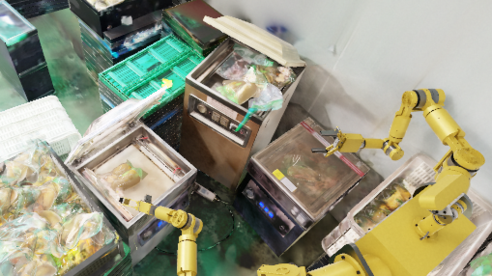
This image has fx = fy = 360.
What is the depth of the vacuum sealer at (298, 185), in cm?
179.2
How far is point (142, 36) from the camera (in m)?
2.50
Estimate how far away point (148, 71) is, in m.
2.12
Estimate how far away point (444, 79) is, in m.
1.51
